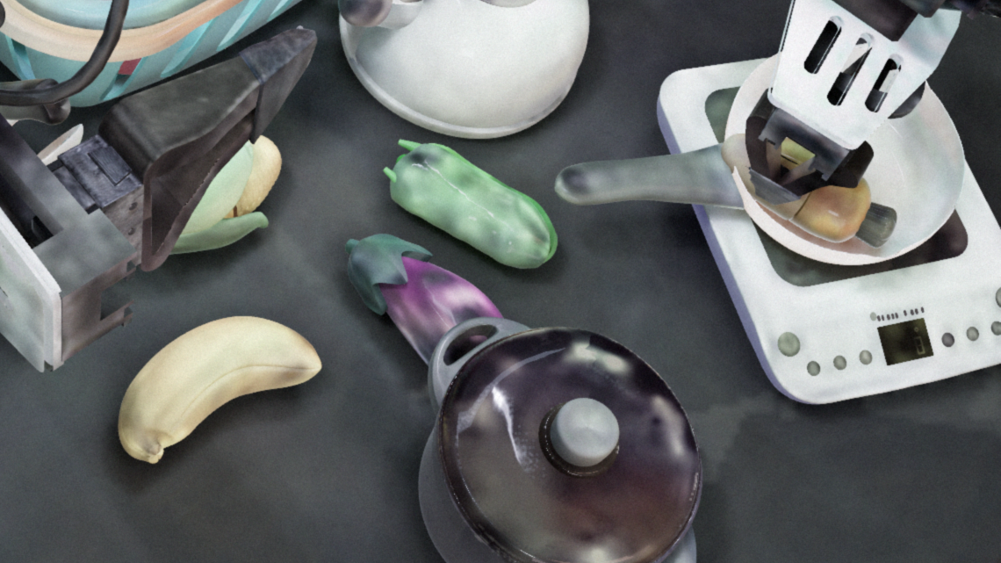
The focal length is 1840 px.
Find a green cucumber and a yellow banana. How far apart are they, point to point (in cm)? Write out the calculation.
Green cucumber: pixel (432, 182), depth ≈ 85.2 cm
Yellow banana: pixel (251, 357), depth ≈ 78.3 cm
Offset across the image ≈ 10.8 cm
Depth offset = 85.2 - 78.3 = 6.9 cm
Distance = √(offset across the image² + depth offset²) = √(10.8² + 6.9²) = 12.8 cm
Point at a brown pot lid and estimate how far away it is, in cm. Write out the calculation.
Position in the image: (547, 488)
Opposite edges: (470, 357), (665, 552)
Size in the image = √((665 - 470)² + (552 - 357)²) = 276 px
Physical size ≈ 11.3 cm
Distance = focal length · physical size / size in the image = 1840 · 11.3 / 276 = 75.3 cm
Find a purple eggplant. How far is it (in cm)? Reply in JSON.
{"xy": [389, 282], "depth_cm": 82.0}
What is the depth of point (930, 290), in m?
0.892
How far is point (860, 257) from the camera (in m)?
0.850
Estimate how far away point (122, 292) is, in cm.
47.1
